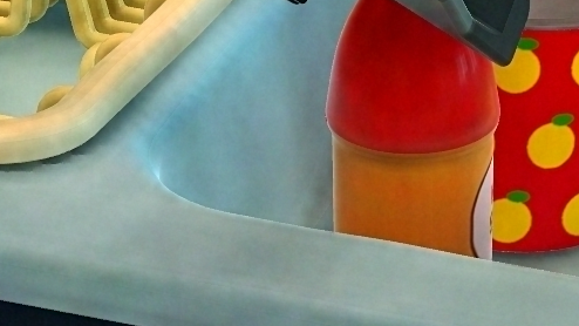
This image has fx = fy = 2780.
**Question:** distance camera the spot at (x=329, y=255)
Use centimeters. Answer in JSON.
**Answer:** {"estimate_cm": 50.7}

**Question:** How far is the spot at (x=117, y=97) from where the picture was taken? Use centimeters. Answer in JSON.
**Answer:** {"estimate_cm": 55.6}

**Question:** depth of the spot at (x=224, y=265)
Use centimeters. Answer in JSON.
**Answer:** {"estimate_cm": 50.5}

